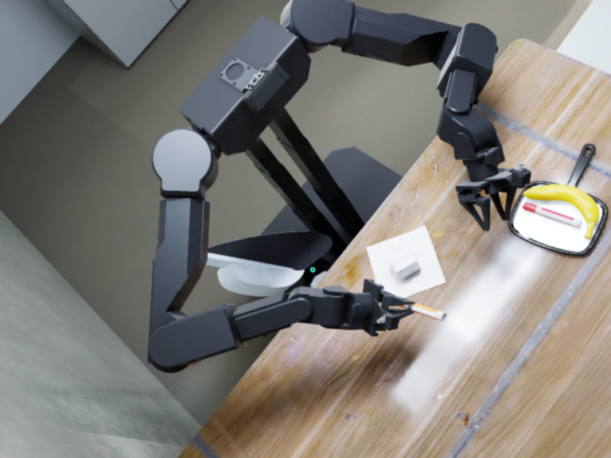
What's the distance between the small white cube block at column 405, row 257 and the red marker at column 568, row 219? 1.2 feet
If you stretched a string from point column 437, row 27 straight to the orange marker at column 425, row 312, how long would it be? 2.0 feet
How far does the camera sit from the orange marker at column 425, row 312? 4.1 feet
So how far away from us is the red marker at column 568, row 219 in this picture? 4.5 feet
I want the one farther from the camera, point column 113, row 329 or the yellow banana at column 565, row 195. point column 113, row 329
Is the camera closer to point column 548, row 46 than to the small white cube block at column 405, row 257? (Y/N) N
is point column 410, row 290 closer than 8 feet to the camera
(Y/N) Y
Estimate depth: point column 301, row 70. 4.3 feet
